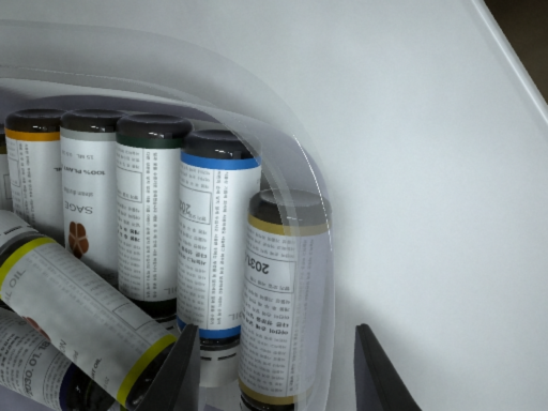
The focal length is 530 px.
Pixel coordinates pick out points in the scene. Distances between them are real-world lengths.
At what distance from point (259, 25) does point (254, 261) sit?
2.73 inches

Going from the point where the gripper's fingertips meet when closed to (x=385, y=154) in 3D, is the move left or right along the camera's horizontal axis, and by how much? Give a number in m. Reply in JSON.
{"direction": "right", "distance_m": 0.030}

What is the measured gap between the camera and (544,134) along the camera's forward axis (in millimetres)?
128

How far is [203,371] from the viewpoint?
164 millimetres

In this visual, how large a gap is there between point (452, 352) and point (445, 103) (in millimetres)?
71

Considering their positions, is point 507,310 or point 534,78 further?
point 534,78

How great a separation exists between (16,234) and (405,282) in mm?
120

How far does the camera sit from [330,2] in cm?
14.4

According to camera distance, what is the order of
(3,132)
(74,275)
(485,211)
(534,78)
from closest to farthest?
(485,211) → (74,275) → (3,132) → (534,78)

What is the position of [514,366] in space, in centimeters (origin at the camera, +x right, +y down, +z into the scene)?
(6.6, 4.4, 14.5)

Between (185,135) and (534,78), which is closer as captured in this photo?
(185,135)

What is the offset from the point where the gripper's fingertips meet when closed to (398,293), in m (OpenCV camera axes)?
(0.036, -0.008, 0.028)

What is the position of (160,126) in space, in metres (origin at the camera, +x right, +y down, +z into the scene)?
(-0.033, -0.023, 0.152)

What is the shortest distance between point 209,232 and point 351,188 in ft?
0.142

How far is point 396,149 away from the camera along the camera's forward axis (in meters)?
0.145

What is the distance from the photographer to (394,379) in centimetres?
10.6

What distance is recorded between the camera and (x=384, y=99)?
0.144 meters

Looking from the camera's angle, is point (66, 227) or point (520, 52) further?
point (520, 52)

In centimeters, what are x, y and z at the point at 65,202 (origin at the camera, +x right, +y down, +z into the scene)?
(-6.8, -0.1, 17.3)

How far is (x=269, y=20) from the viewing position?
15.4cm

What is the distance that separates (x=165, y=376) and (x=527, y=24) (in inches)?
32.40

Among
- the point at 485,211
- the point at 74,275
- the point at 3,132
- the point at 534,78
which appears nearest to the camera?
the point at 485,211

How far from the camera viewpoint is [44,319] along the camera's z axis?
15.3 centimetres

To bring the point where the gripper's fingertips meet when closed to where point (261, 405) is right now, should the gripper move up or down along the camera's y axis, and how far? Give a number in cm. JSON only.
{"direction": "down", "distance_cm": 2.5}

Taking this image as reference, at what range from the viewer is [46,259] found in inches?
6.30

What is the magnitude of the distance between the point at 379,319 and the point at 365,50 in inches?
3.10

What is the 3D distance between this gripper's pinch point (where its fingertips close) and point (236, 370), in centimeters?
4.7
